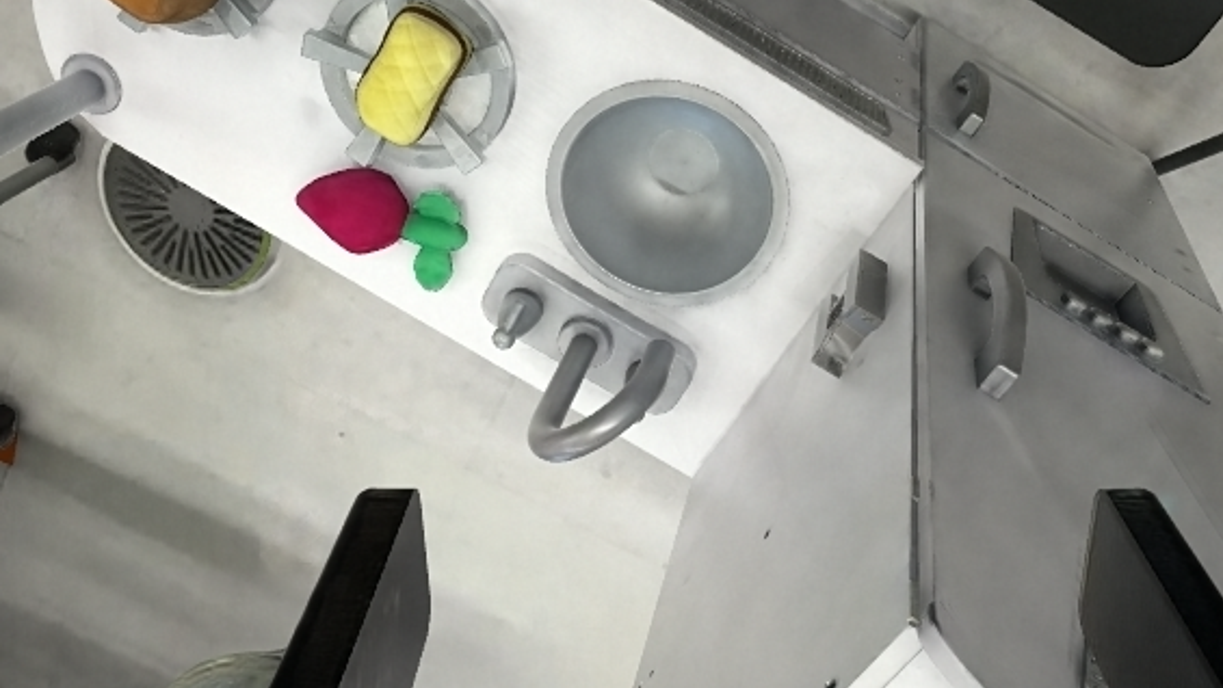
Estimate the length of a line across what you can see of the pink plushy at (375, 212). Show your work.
Actual size ≈ 10.5 cm
Edge pixels: (311, 181), (453, 250)
Size in the image = √((453 − 311)² + (250 − 181)²) = 158 px
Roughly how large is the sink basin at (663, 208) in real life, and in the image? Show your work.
Actual size ≈ 16.5 cm
Edge pixels: (545, 193), (790, 193)
Size in the image = 790 − 545 = 245 px
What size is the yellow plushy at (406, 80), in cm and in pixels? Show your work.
Actual size ≈ 8.5 cm
Edge pixels: (376, 132), (445, 15)
Size in the image = √((445 − 376)² + (132 − 15)²) = 136 px
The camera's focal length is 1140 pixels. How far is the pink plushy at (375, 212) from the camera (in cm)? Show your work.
Distance from the camera = focal length × actual size ÷ size in the image = 1140 × 10.5 ÷ 158 = 75.8 cm
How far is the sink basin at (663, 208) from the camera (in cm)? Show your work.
Distance from the camera = focal length × actual size ÷ size in the image = 1140 × 16.5 ÷ 245 = 76.8 cm
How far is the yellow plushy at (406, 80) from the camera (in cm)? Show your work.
Distance from the camera = focal length × actual size ÷ size in the image = 1140 × 8.5 ÷ 136 = 71.2 cm
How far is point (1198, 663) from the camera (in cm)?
11.6
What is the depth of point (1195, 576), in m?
0.126
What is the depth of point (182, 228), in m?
1.394
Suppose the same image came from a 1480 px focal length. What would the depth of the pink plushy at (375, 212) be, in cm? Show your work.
Distance from the camera = focal length × actual size ÷ size in the image = 1480 × 10.5 ÷ 158 = 98.4 cm
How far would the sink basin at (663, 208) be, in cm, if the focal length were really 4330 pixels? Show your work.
Distance from the camera = focal length × actual size ÷ size in the image = 4330 × 16.5 ÷ 245 = 291.6 cm
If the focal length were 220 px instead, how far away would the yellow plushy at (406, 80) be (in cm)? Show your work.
Distance from the camera = focal length × actual size ÷ size in the image = 220 × 8.5 ÷ 136 = 13.8 cm
